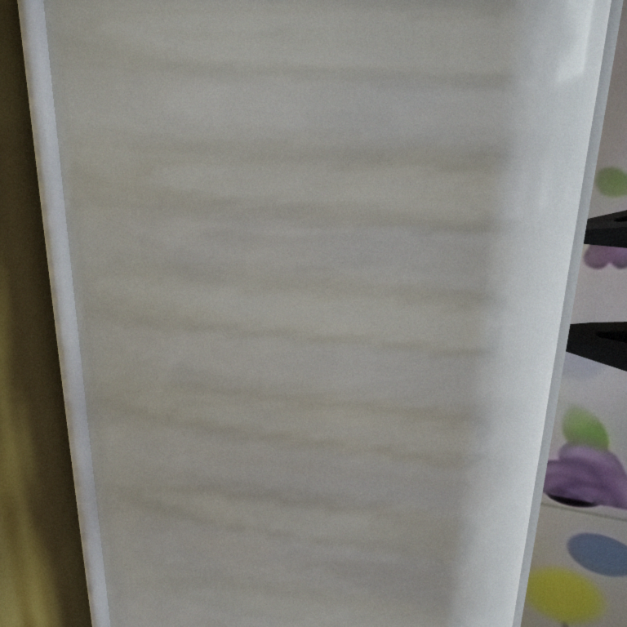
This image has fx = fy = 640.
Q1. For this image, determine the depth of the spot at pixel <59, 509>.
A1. ~10.9 cm

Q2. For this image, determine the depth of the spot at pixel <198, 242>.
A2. ~8.3 cm

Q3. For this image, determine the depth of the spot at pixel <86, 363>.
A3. ~9.2 cm

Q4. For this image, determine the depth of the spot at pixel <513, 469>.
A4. ~8.7 cm

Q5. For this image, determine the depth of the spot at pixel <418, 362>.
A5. ~8.2 cm

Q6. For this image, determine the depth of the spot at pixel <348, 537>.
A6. ~9.3 cm

